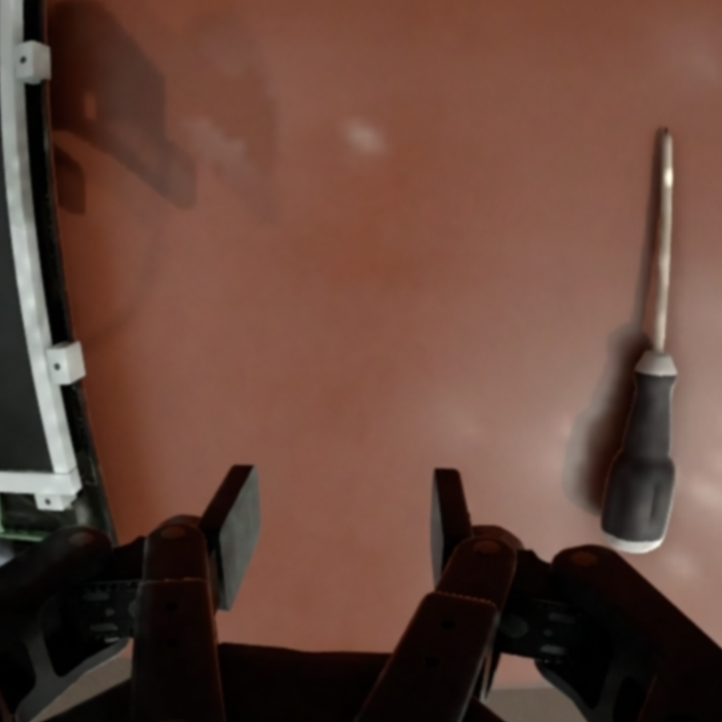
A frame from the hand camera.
Measured along the approach axis, the fingertips are short of the black handled screwdriver at pixel (646, 489) by 8 cm.
The alignment correction needed for the black handled screwdriver at pixel (646, 489) in the tool frame is 12 cm to the right and 4 cm down.
